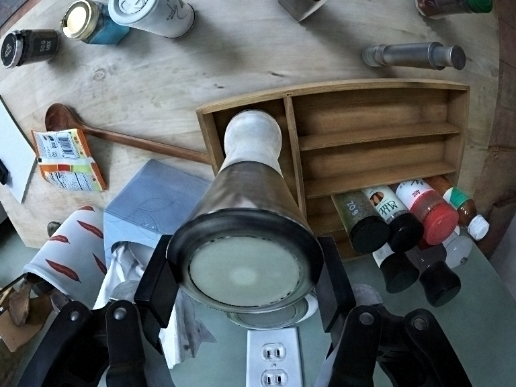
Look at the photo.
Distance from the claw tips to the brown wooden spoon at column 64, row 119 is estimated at 36.7 centimetres.
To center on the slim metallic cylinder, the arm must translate right.
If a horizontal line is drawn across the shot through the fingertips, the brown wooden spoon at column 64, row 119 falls above it.
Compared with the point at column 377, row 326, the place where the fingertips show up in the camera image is higher.
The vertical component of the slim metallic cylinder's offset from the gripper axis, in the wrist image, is 10.3 centimetres up.
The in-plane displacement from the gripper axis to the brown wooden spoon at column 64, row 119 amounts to 30.3 centimetres left and 4.4 centimetres up.
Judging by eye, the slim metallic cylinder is 12.1 centimetres from the camera.
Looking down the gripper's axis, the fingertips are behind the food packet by 16.5 centimetres.
